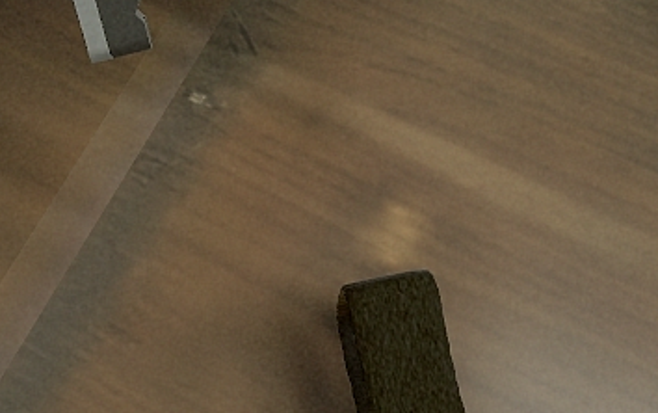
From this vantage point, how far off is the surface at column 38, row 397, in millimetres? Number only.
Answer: 243
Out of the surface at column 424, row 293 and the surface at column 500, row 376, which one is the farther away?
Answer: surface at column 500, row 376
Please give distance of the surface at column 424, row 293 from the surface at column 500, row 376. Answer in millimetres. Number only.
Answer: 58
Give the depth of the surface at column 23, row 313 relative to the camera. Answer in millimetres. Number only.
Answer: 253
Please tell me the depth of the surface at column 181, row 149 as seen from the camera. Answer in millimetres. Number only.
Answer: 277
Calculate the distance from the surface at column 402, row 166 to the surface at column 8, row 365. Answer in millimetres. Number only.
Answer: 147
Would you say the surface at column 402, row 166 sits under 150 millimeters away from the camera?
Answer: No.
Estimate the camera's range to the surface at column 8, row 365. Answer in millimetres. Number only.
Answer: 246
